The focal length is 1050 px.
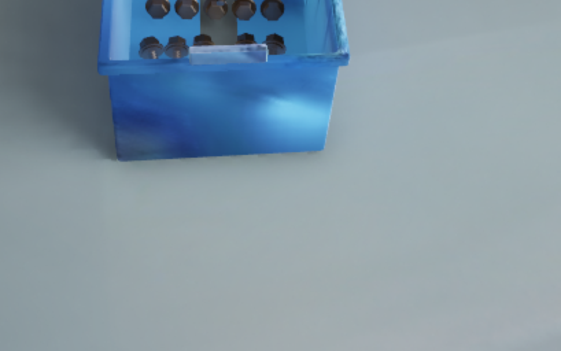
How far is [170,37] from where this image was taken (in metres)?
0.454

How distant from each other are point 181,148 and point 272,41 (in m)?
0.070

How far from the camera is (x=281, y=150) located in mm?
426

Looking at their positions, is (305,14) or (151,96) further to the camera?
(305,14)

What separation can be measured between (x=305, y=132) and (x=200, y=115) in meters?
0.043

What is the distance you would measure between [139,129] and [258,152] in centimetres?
5.0

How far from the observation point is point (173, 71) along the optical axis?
381mm

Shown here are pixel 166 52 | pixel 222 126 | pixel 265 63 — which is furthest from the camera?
pixel 166 52

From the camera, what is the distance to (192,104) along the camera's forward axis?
0.400m

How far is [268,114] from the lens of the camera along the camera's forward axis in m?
0.409

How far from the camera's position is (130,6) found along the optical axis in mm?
476

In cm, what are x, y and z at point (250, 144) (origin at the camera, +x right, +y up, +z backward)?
(-1.2, 1.2, -42.1)

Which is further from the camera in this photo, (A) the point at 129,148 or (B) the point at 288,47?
(B) the point at 288,47

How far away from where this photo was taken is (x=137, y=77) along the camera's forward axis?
0.385m

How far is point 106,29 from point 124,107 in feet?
0.097

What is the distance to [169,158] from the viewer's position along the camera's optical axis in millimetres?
421

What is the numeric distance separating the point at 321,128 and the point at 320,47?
37 millimetres

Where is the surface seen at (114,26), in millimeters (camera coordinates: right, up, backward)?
(-63, 56, -400)

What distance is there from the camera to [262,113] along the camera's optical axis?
408mm

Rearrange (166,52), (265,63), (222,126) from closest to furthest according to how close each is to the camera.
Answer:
(265,63), (222,126), (166,52)

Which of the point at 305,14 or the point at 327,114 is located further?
the point at 305,14

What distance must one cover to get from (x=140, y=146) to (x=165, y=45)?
0.222ft

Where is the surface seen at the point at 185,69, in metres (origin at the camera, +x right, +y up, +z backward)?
(-0.034, 0.038, -0.381)
